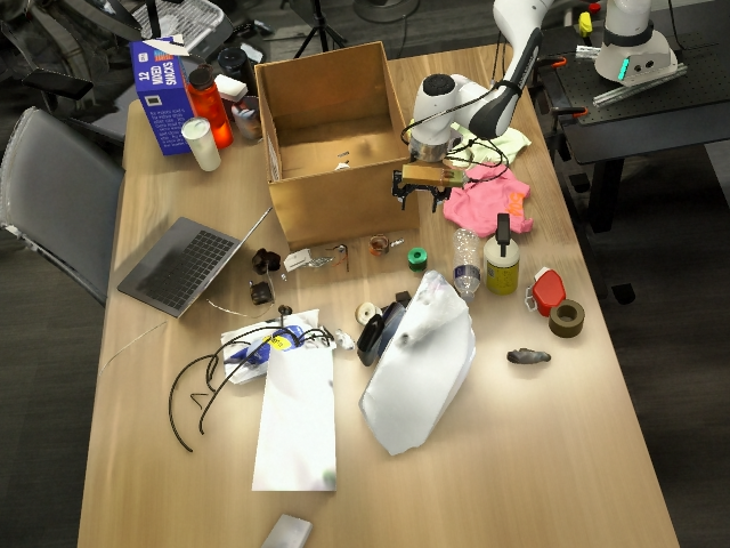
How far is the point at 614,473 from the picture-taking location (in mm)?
1722

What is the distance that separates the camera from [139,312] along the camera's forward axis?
2.12 m

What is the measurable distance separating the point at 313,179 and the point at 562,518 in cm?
94.7

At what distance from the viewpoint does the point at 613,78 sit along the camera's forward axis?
229.1 cm

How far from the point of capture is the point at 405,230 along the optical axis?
7.163ft

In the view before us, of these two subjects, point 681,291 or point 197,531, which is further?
point 681,291

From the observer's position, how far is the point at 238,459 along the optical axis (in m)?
1.84

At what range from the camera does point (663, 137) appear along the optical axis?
7.263ft

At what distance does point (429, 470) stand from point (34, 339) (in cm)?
179.3

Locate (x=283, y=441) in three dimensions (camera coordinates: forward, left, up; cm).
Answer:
(174.6, 17.3, -35.5)

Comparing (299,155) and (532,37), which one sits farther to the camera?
(299,155)

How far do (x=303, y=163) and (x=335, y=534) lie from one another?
1077 millimetres

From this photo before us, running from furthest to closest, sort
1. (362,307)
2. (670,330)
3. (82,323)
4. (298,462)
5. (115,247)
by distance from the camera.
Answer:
(82,323) > (670,330) > (115,247) > (362,307) > (298,462)

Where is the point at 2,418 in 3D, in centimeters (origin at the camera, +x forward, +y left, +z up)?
(277.8, 122.1, -48.7)

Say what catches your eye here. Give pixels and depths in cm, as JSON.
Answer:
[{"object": "orange bottle", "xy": [199, 77], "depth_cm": 227.7}, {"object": "red tape dispenser", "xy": [548, 289], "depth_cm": 195.8}, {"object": "brown cardboard box", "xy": [293, 98], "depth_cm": 234.7}, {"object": "white paper sheet", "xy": [284, 466], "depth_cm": 171.1}, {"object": "laptop", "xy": [186, 267], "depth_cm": 217.7}, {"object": "plastic bag", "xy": [440, 364], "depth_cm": 175.2}]

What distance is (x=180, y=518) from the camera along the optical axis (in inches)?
69.64

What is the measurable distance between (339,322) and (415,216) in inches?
13.85

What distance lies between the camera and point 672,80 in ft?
7.62
